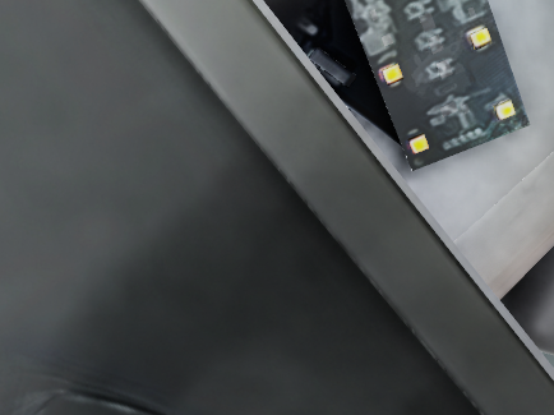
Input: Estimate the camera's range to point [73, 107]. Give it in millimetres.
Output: 202 millimetres
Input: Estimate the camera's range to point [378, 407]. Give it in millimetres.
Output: 229 millimetres
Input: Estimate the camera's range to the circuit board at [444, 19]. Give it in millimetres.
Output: 261 millimetres
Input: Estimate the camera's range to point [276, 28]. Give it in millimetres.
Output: 185 millimetres
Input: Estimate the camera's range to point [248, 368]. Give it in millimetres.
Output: 226 millimetres
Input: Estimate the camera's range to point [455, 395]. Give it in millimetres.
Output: 227 millimetres
